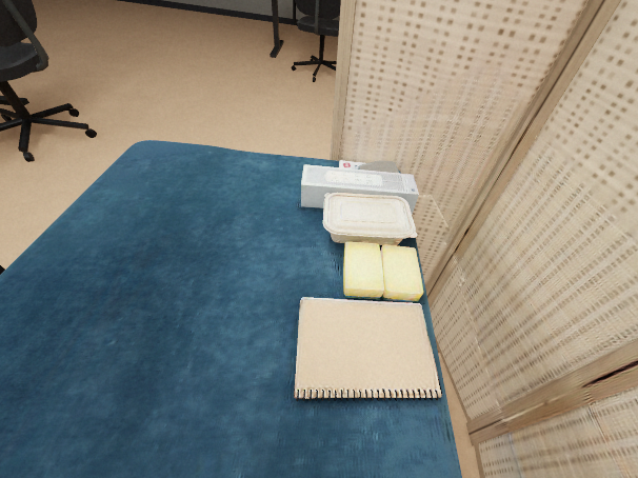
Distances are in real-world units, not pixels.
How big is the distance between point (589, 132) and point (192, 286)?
2.614ft

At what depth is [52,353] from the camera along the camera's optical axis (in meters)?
0.451

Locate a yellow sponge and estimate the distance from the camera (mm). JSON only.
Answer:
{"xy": [410, 290], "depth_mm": 492}

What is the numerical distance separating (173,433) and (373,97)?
751 millimetres

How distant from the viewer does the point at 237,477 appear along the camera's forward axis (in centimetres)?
35.3

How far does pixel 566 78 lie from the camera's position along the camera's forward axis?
0.549m

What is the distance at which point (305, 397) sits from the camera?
0.406 meters

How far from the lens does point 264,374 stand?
0.430 m

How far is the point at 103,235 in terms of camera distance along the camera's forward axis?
60.1 cm

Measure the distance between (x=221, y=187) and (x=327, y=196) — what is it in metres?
0.259

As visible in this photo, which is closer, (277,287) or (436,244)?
(277,287)

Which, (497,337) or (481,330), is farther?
(481,330)

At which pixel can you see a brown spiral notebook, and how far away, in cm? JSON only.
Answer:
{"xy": [329, 363], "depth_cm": 42.7}

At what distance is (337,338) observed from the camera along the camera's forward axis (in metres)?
0.451

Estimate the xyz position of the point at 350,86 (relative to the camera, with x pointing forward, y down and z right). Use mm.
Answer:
(722, -377, 83)

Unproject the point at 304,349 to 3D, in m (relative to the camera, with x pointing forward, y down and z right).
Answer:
(0.441, 0.163, -0.017)

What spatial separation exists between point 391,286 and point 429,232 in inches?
20.15

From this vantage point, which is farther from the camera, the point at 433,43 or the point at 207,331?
the point at 433,43

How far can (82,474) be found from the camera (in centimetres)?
36.0
